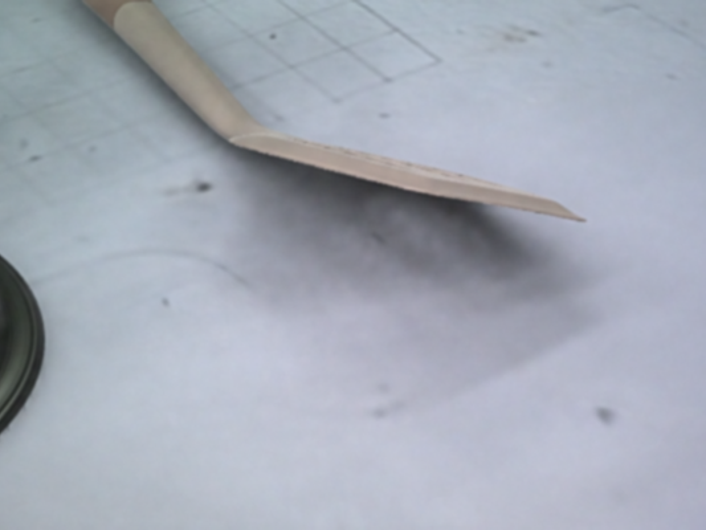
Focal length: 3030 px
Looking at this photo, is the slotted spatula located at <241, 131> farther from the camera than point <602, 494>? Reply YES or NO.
YES

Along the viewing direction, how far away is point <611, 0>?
958mm

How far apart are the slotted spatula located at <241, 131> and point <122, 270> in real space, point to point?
61mm

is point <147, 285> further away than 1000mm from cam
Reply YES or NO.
NO

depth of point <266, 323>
812mm

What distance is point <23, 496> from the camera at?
752mm

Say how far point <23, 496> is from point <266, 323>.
94mm

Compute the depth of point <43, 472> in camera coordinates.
760mm

